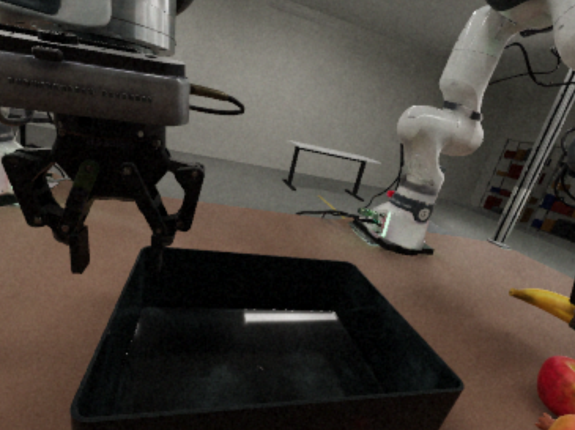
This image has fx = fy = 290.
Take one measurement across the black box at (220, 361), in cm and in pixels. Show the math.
Actual size ≈ 33.4 cm
Endpoints: (80, 385), (415, 330)
Apparent size = √((415 − 80)² + (385 − 330)²) = 339 px
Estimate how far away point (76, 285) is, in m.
0.43
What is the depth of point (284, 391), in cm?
33.2
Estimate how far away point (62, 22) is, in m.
0.16
